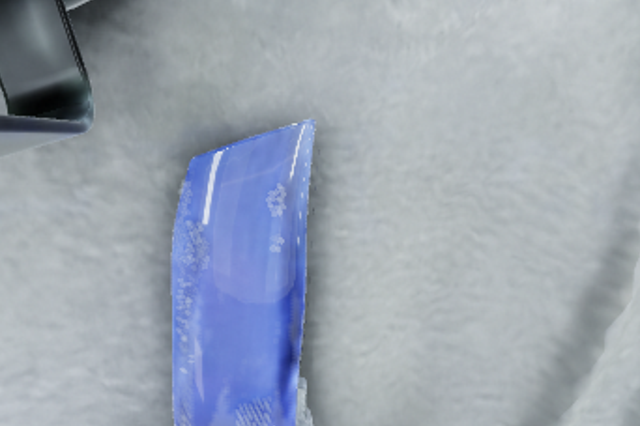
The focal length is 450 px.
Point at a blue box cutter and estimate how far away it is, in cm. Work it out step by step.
Location: (253, 322)
Edges: (172, 340), (300, 341)
Span in pixels = √((300 - 172)² + (341 - 340)²) = 128 px
Physical span ≈ 3.2 cm
Distance = focal length × physical span / span in pixels = 450 × 3.2 / 128 = 11.2 cm
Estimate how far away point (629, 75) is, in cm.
11.3
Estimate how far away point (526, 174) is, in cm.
11.9
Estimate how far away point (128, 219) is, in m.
0.11
